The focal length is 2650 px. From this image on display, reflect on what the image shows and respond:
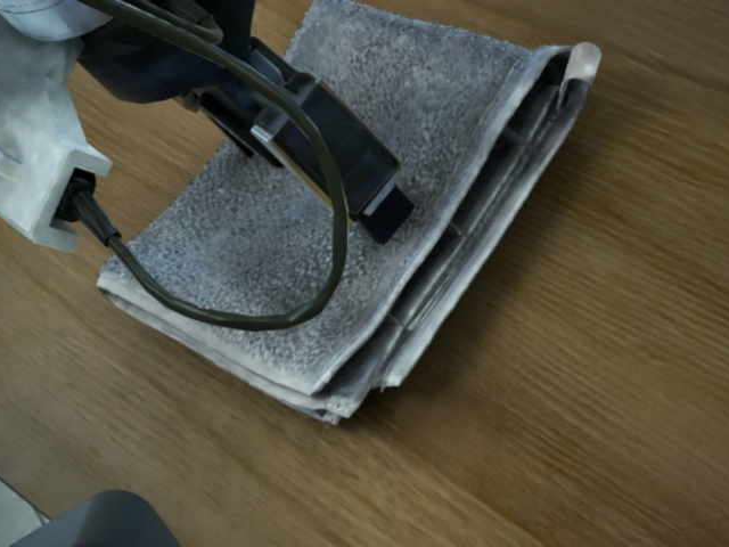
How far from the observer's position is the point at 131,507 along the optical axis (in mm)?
550

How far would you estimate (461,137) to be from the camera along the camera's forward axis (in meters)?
1.071

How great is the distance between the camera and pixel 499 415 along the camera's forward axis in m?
1.016

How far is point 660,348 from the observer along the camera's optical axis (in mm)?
993

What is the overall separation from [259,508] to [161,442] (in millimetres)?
69

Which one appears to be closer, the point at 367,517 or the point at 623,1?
the point at 367,517

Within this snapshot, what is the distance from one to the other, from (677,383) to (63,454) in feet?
0.946

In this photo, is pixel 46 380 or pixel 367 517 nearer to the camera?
pixel 367 517

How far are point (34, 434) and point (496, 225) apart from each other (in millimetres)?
238

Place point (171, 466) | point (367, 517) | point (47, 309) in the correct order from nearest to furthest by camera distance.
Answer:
point (367, 517) < point (171, 466) < point (47, 309)

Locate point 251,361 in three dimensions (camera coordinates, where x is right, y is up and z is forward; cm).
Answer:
(-4.6, -3.6, 106.8)

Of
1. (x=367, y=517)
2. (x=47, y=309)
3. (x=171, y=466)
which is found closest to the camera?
(x=367, y=517)

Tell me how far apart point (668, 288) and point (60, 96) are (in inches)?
9.48

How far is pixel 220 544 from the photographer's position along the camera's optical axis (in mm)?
1053

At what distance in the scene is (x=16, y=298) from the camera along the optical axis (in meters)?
1.202

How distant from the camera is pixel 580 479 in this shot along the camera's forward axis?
0.978 m

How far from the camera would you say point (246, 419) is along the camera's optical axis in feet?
3.557

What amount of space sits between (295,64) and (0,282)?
0.587 ft

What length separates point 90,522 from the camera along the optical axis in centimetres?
54.1

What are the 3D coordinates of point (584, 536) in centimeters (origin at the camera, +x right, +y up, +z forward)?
(8.0, -9.5, 96.3)

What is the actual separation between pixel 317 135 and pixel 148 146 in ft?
1.185

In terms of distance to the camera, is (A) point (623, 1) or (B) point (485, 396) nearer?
(B) point (485, 396)

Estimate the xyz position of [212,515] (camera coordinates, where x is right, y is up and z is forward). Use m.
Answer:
(-0.061, -0.097, 1.064)
